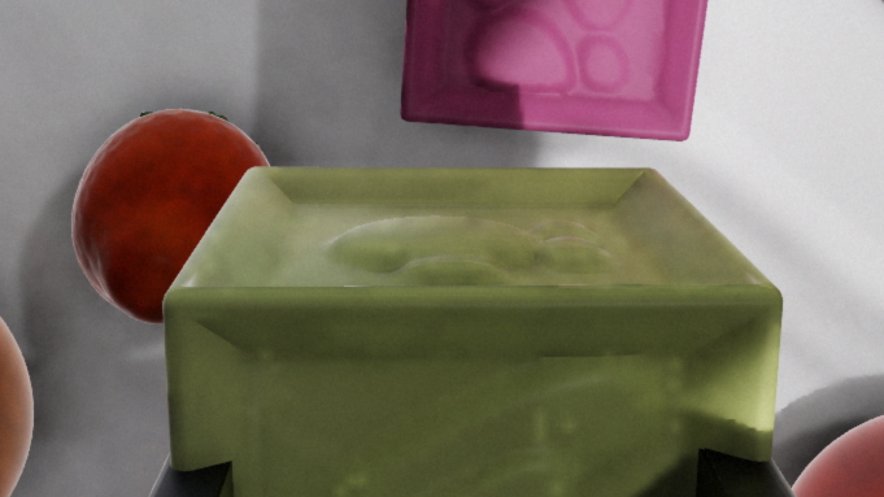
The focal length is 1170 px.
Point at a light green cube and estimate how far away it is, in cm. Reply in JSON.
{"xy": [570, 303], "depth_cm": 10.1}
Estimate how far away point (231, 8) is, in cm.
26.4
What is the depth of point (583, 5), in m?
0.21
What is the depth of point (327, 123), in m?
0.27
